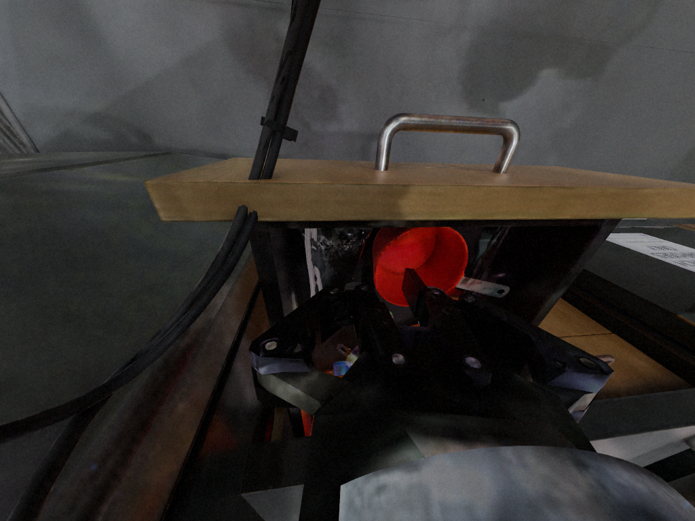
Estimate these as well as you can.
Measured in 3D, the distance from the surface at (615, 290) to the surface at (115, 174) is 106.1 cm.
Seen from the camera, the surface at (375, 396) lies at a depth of 6.4 cm.
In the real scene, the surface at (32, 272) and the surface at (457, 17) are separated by 110.2 cm, point to point.
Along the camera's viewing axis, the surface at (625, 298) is 42.6 cm out.
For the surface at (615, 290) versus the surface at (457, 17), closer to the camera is the surface at (615, 290).
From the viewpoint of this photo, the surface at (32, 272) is 16.5 cm away.
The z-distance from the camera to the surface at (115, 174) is 39.7 cm.
